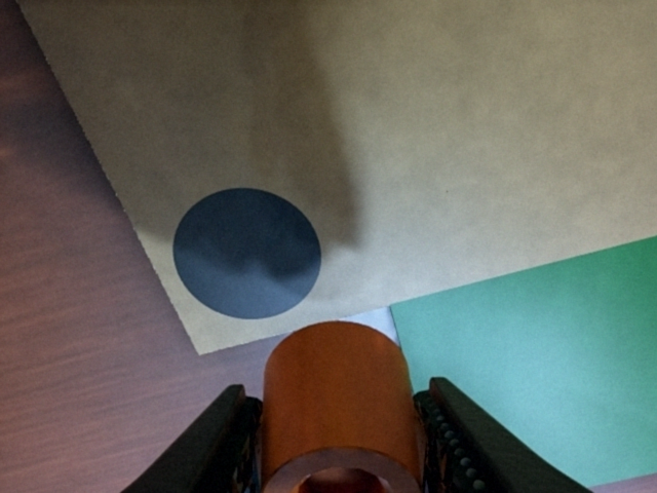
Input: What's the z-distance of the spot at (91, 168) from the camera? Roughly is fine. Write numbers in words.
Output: eleven centimetres
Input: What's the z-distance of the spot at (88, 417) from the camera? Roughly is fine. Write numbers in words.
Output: fourteen centimetres
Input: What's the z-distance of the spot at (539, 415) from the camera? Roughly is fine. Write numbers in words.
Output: fourteen centimetres
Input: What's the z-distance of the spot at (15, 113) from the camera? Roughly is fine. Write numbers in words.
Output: ten centimetres
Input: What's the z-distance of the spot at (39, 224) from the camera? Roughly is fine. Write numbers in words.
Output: eleven centimetres
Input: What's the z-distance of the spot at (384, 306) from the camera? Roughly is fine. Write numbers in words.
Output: twelve centimetres
